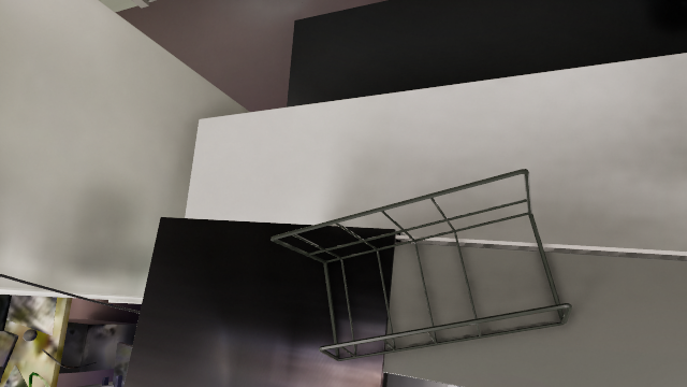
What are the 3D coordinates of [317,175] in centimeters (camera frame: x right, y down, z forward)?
(-5.7, -3.8, 97.5)

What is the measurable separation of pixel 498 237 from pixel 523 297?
43.6cm

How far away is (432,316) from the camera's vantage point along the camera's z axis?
408mm

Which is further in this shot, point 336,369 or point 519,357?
point 336,369

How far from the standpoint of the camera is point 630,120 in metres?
0.770

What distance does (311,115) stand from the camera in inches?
40.21

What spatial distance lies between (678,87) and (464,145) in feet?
1.180

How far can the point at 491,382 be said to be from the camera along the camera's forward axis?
377 millimetres

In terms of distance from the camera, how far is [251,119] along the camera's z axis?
1.084 m

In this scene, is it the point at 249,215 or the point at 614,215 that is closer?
the point at 614,215

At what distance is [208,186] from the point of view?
108.1 cm

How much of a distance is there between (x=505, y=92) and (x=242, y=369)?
27.13 inches

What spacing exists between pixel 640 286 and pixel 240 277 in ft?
1.224

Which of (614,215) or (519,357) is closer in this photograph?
(519,357)

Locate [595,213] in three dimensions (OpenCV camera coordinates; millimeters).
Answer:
(422, 33, 754)

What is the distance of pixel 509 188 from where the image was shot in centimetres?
81.7

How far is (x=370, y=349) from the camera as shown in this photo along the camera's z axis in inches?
16.50

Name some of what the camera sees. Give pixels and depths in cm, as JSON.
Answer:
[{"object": "wire basket", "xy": [377, 210], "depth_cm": 33.7}]
